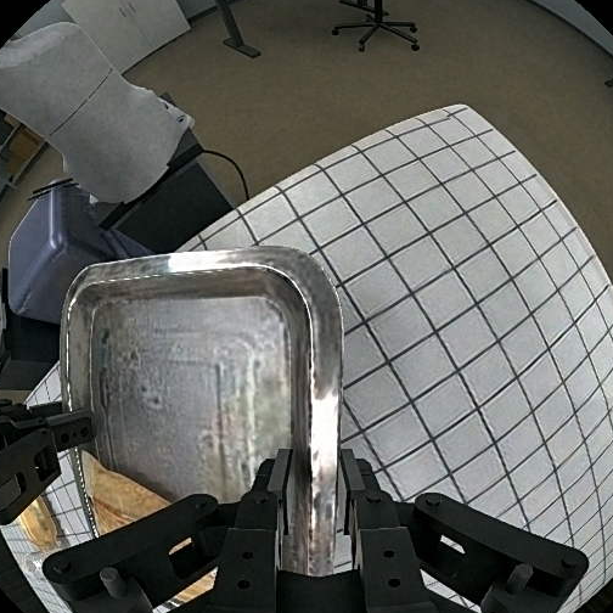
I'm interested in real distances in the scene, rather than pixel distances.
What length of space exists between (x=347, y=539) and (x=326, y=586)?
212 mm

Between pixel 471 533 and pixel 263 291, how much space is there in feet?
0.408

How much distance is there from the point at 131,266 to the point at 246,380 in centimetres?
9.0

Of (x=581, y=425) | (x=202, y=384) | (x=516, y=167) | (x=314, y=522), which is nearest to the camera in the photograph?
(x=314, y=522)

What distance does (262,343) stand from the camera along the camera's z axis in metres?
0.132

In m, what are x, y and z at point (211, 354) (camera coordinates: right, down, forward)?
(-0.048, 0.024, 0.135)

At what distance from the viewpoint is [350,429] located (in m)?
0.213

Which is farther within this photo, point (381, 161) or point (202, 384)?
point (381, 161)

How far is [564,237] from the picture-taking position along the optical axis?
21.1cm

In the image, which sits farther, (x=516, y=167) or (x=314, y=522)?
(x=516, y=167)

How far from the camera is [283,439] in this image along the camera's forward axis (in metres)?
0.124

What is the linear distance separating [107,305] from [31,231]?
0.423 m

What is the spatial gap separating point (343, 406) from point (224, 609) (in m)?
0.199

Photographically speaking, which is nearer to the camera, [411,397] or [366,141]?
[411,397]

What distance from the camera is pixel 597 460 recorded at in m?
0.153

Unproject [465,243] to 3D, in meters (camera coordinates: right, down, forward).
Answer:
(0.145, -0.059, 0.229)

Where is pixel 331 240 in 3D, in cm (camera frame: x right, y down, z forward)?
(2.2, -6.0, 25.0)

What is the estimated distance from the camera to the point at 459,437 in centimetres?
19.6

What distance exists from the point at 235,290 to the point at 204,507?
0.315ft

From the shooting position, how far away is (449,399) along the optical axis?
20.5 cm

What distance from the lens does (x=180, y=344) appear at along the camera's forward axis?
13.9cm

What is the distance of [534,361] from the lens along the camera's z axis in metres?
0.195

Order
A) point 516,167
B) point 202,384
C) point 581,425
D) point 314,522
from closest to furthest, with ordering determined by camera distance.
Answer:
1. point 314,522
2. point 202,384
3. point 581,425
4. point 516,167
